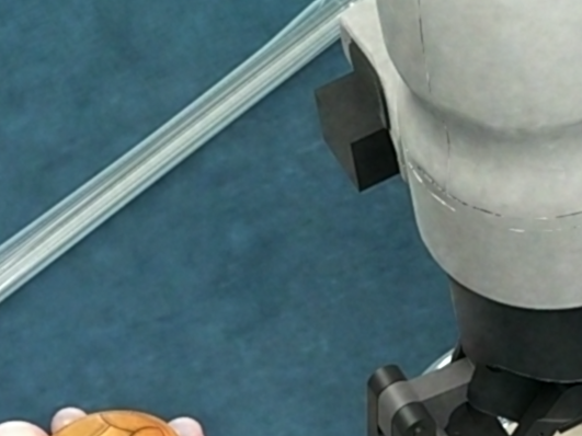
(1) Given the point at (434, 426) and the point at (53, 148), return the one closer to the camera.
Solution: the point at (434, 426)
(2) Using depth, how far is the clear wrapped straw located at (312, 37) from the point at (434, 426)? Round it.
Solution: around 1 foot
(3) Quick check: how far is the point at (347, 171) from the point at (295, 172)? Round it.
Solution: around 1 foot
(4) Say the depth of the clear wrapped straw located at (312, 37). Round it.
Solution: around 6 feet
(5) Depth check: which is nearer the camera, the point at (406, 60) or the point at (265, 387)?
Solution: the point at (406, 60)
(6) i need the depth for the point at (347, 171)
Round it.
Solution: around 6 feet
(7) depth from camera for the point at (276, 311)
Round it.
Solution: around 6 feet
